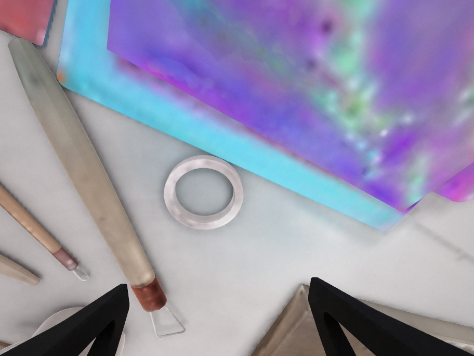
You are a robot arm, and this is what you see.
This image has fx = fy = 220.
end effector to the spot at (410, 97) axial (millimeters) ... 60
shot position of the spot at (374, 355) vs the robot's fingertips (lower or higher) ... lower
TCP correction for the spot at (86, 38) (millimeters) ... left: 80, up: 128
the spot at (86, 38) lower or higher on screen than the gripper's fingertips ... higher
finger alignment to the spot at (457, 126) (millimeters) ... right: 168, up: 76
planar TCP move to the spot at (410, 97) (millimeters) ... right: 127, up: 94
